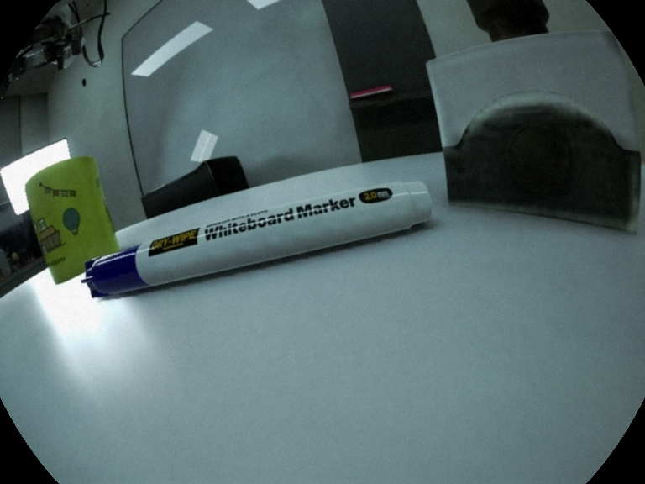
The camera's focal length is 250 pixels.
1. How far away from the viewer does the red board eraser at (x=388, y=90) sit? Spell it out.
six hundred twenty millimetres
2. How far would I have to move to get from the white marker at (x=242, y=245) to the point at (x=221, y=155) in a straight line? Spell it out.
nine hundred eighty-three millimetres
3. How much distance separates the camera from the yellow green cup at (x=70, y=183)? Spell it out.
one hundred twenty-one millimetres
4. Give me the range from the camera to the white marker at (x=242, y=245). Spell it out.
sixty-four millimetres
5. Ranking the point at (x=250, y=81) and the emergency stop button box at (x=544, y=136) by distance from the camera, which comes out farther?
the point at (x=250, y=81)
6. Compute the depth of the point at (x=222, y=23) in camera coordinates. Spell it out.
six hundred seventy-four millimetres
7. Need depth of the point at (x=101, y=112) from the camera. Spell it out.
one thousand four millimetres
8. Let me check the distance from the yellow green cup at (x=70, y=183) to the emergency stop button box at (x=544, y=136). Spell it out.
two hundred eighty millimetres
